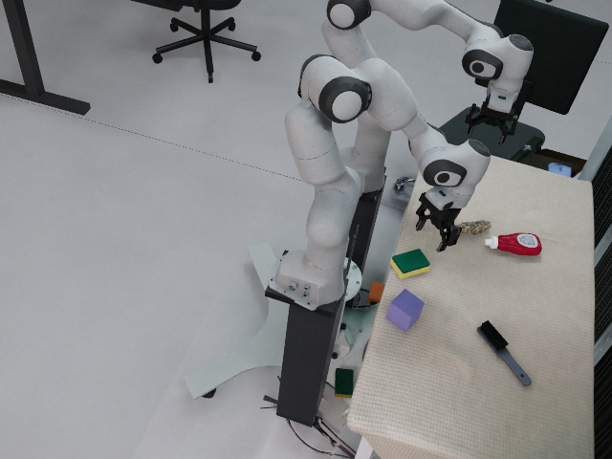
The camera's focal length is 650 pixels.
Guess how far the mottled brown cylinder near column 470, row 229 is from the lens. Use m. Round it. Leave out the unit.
2.1
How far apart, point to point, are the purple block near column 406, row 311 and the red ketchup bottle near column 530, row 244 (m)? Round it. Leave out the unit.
0.5
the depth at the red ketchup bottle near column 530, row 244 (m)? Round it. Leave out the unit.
2.1
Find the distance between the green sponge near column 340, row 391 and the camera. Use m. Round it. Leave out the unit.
2.4
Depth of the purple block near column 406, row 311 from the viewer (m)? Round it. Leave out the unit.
1.8
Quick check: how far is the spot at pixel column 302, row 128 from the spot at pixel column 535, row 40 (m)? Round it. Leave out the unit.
1.7
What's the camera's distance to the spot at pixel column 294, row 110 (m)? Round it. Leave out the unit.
1.5
